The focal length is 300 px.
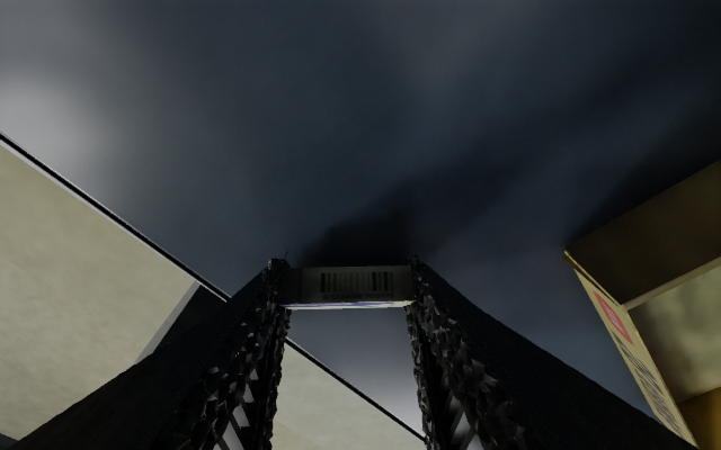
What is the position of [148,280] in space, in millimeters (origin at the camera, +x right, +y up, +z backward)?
(-820, -215, -1155)

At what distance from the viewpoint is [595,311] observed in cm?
11.9

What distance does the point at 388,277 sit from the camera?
89 millimetres

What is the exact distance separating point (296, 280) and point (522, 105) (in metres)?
0.081

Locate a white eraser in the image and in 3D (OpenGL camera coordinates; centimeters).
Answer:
(337,284), at (-0.7, -1.7, -8.8)

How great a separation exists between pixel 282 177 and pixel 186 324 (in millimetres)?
259

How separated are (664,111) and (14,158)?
4.748 ft

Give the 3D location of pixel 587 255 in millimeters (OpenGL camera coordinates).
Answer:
(72, -10, -95)

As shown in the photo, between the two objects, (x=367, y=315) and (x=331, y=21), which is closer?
(x=331, y=21)

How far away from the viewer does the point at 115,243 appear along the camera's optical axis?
1.077m

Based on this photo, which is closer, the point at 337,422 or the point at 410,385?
the point at 410,385

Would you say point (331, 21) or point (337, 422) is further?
point (337, 422)

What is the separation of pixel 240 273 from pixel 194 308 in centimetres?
23.6

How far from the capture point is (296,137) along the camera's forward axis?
85 millimetres

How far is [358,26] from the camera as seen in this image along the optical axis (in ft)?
0.240

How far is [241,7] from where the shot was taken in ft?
0.232

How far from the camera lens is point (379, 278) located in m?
0.089

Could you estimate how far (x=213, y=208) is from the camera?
94 millimetres
